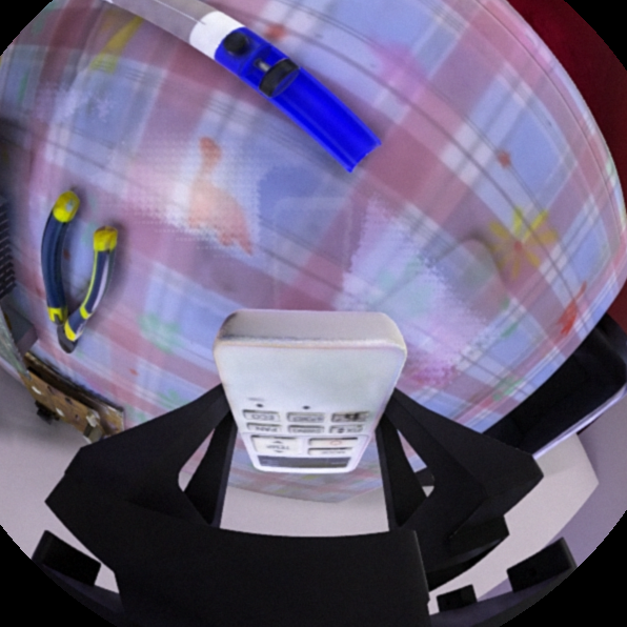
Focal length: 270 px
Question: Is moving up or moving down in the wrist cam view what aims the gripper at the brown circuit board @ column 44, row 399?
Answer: Down

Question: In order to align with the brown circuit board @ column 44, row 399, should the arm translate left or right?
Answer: Left

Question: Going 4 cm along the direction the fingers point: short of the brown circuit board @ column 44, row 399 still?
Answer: Yes

